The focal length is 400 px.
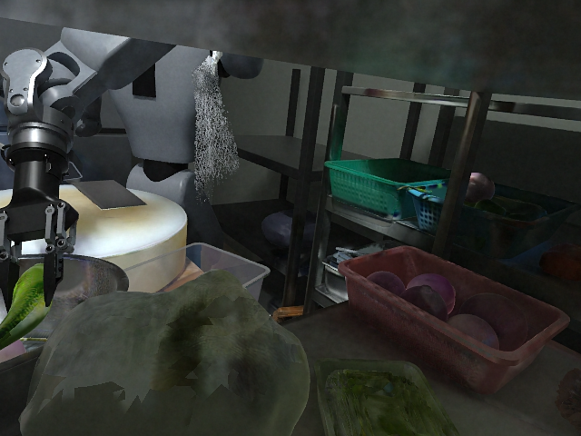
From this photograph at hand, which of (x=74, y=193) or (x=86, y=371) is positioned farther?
(x=74, y=193)

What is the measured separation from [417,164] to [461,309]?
2.367ft

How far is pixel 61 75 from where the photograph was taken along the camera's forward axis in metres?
0.518

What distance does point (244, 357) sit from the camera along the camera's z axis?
0.303 meters

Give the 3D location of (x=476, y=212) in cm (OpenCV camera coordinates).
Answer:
(35.4, -1.1, 76.6)

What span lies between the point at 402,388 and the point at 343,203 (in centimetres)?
67.8

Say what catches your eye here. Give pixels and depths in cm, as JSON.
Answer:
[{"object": "plastic basket", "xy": [526, 237], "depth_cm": 76.2}, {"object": "steel cleaver", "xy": [113, 197], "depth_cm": 83.5}]

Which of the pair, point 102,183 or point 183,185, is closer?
point 102,183

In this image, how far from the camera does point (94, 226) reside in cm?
67.9

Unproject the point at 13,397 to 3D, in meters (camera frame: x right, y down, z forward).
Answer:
(-0.221, 0.143, 0.310)

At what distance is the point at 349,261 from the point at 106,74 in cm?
45.1

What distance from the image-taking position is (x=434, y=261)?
27.65 inches

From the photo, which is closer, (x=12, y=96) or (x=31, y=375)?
(x=31, y=375)

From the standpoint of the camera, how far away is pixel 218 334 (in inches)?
12.04

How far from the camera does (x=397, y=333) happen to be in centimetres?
56.7

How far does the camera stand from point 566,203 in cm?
94.4

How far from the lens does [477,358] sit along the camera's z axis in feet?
1.540

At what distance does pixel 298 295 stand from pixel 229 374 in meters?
1.405
